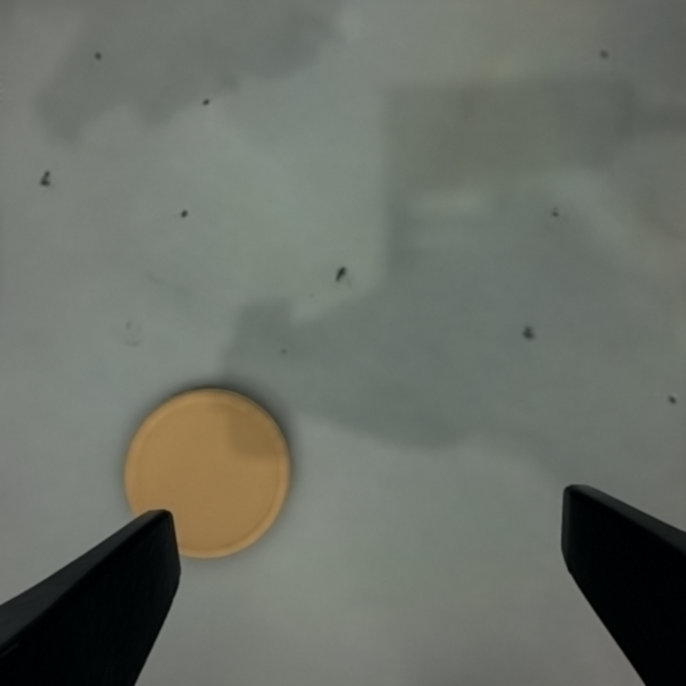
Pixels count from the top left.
Prompt: Between the point at (281, 545) and the point at (89, 611), which is further from where the shot was taken?
Response: the point at (281, 545)

Prompt: Taking depth into account, what's the distance between the wooden coaster located at (213, 471) and the point at (517, 603)?
Response: 14.7 cm

Prompt: how far between the point at (292, 175) and the point at (156, 494)
Response: 15.8 cm

Prompt: depth of the point at (156, 494)
Response: 19.2 cm

Prompt: what is distance of the wooden coaster located at (213, 471) to the camera
Response: 19.2 cm

